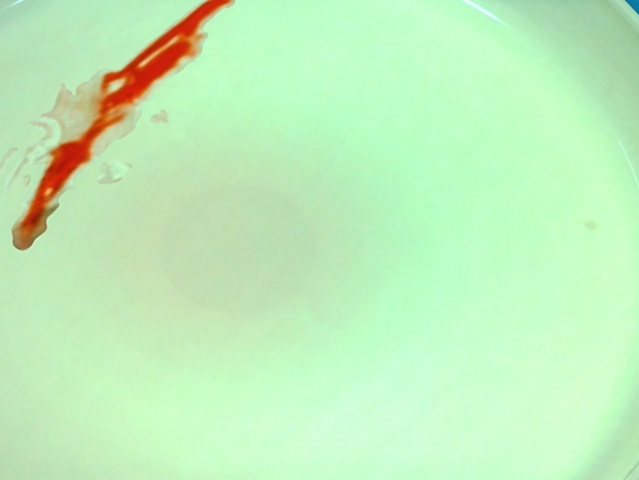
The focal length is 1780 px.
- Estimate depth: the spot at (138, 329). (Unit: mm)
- 336 mm
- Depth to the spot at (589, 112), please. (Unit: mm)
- 369 mm
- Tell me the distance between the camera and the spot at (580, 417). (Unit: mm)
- 326 mm
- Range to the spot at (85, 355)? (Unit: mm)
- 332 mm
